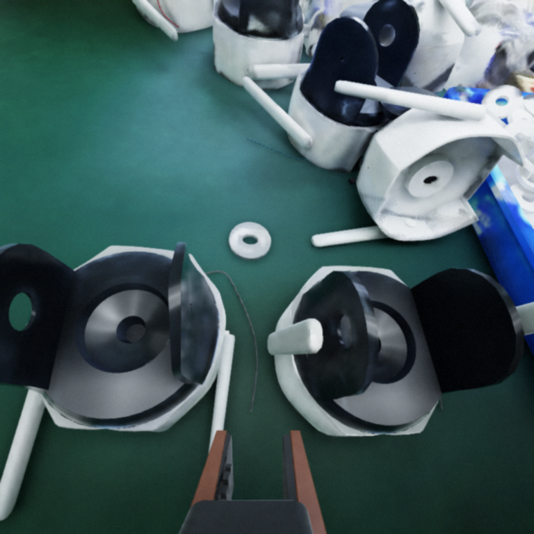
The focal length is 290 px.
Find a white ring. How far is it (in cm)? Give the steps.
Pixel: (247, 251)
Endpoints: (228, 240), (270, 240)
Apparent size = 270 - 228 = 42 px
True size ~ 4.3 cm
Distance = focal length * true size / apparent size = 290 * 4.3 / 42 = 29.7 cm
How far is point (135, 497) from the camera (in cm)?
19.8
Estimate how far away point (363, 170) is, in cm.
29.3
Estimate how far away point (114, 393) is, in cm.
16.0
